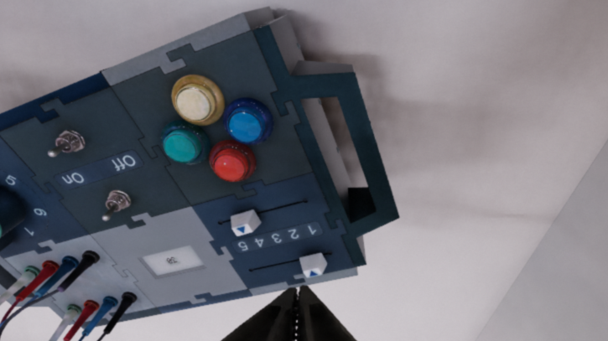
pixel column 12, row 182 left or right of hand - Left
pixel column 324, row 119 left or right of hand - Right
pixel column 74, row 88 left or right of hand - Left
